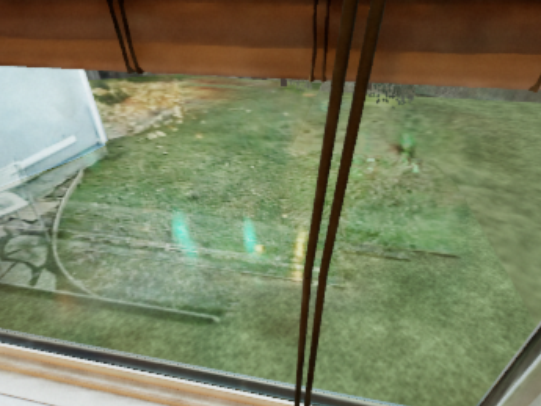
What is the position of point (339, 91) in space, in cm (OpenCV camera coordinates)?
(0.8, -1.1, 3.5)

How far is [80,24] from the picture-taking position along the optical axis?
0.09 meters

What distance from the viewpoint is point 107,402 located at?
32.2cm

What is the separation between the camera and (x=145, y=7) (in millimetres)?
84

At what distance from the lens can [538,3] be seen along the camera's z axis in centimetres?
6.5

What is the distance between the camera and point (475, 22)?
0.07 meters

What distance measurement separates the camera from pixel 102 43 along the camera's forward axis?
0.09m

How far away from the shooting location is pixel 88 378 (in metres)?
0.34

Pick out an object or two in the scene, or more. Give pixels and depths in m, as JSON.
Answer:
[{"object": "blind cord", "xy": [364, 76], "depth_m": 0.034}]

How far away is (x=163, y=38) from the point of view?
0.283ft

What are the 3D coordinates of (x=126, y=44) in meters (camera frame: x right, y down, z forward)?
(-0.038, -0.040, 0.090)
